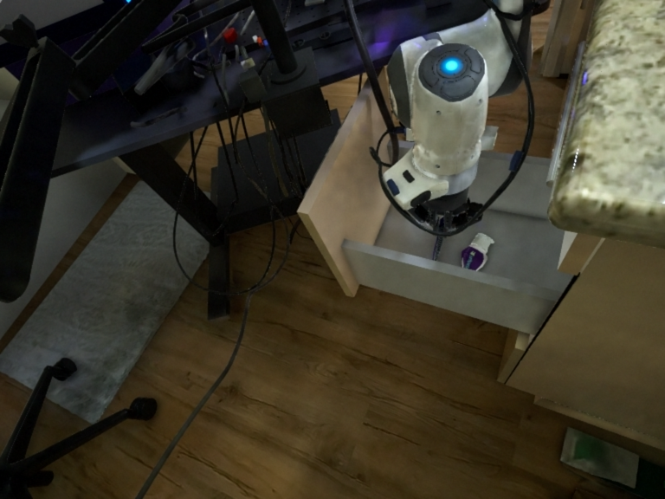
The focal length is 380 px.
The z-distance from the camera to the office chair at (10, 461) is 39.7 in.
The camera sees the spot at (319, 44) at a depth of 24.2 in.
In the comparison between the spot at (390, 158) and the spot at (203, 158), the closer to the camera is the spot at (390, 158).
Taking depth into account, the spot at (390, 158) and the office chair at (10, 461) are 49.2 in apart.
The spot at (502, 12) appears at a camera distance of 16.5 in.
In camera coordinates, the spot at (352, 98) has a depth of 64.1 in.
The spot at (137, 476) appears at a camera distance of 42.4 in.
